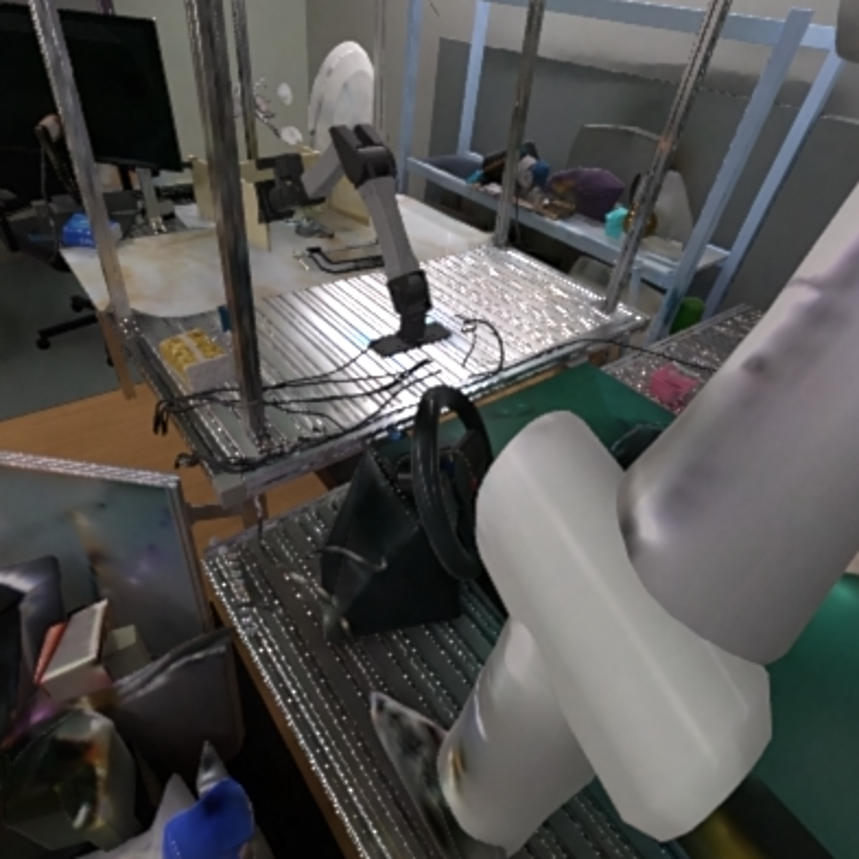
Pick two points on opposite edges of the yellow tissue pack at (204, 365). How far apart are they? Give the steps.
True size ≈ 13.6 cm
Endpoints: (175, 336), (222, 384)
Apparent size = √((222 − 175)² + (384 − 336)²) = 67 px
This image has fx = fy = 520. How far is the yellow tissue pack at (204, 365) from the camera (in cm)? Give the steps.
Depth = focal length × true size / apparent size = 520 × 13.6 / 67 = 105.6 cm
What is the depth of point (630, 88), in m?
2.347
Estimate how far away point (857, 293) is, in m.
0.251
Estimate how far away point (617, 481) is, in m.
0.351
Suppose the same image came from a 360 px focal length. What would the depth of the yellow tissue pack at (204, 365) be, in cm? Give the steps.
Depth = focal length × true size / apparent size = 360 × 13.6 / 67 = 73.1 cm
